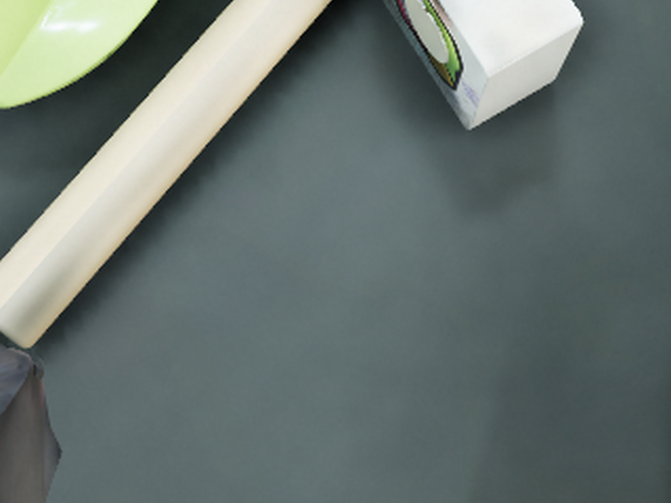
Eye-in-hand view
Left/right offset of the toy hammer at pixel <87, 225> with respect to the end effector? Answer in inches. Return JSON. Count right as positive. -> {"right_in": -2.3}
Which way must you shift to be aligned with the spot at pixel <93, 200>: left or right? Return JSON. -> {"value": "left"}
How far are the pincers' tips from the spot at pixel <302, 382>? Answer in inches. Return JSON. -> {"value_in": 7.8}
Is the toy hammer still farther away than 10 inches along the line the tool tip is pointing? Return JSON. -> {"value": false}
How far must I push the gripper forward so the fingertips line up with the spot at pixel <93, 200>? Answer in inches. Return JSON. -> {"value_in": 5.9}
